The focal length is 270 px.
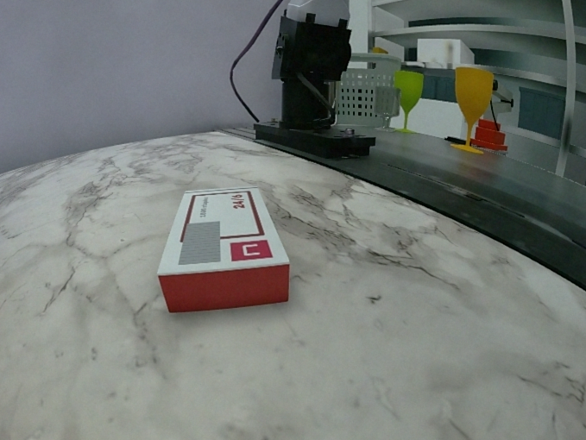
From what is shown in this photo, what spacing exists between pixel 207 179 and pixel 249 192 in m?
0.088

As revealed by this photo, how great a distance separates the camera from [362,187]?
0.184 m

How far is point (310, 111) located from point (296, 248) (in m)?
0.242

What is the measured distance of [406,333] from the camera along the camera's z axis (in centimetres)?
6.5

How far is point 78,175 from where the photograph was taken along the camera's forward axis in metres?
0.221

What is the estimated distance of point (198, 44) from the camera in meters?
0.468

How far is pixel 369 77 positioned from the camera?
0.656m

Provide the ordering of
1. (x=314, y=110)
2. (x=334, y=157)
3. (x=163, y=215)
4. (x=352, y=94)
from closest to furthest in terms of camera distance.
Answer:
(x=163, y=215)
(x=334, y=157)
(x=314, y=110)
(x=352, y=94)

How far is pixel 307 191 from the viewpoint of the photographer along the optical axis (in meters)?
0.171

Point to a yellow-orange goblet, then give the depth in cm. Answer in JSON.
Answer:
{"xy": [471, 104], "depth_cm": 40.5}

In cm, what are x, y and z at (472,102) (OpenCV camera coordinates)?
(34.9, -22.6, 40.0)

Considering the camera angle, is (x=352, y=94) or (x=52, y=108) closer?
(x=52, y=108)

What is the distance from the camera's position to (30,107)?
31.9 cm

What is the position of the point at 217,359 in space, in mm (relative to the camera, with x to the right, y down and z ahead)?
(-18, 34, 57)

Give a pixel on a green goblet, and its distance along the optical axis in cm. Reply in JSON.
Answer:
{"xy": [412, 92], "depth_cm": 60.2}

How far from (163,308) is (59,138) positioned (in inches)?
22.73

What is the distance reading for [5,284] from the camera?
2.49 inches

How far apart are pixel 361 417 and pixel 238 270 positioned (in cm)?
4.7

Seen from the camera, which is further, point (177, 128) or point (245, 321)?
point (177, 128)
